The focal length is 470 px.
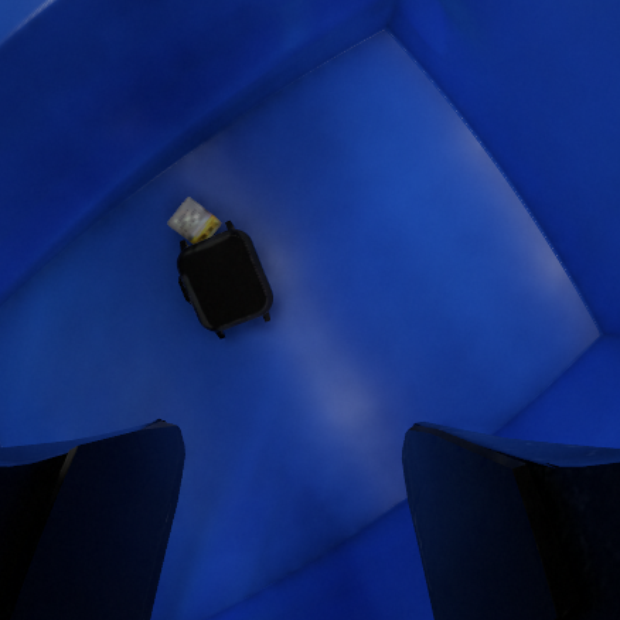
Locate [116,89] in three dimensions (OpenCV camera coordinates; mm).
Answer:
(-71, -81, 150)

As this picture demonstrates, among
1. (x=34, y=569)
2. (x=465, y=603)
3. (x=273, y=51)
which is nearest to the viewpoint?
(x=34, y=569)

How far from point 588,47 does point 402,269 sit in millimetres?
133

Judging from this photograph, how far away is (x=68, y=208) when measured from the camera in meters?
0.193

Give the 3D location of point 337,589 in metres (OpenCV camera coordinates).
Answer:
(0.014, 0.131, 0.194)

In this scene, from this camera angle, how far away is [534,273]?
0.748ft

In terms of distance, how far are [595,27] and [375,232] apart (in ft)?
0.449

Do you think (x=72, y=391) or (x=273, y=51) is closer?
(x=273, y=51)

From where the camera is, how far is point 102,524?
0.061 m

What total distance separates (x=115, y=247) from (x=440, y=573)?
8.06 inches

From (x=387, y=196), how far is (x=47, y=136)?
0.156m

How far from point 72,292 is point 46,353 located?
3.6 centimetres

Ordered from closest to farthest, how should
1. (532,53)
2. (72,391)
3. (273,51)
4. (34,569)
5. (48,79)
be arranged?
(34,569), (48,79), (532,53), (273,51), (72,391)

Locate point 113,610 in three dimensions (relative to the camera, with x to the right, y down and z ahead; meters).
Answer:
(-0.031, 0.049, 0.061)

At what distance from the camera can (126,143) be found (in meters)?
0.182

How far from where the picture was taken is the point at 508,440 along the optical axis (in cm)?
6.7

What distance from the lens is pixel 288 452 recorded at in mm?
225

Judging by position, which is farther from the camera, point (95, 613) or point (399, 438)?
point (399, 438)

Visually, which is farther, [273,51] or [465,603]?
[273,51]

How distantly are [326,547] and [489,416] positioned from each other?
0.109 metres

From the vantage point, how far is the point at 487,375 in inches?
8.97

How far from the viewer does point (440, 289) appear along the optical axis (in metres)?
0.226

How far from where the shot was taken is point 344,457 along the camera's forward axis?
226mm
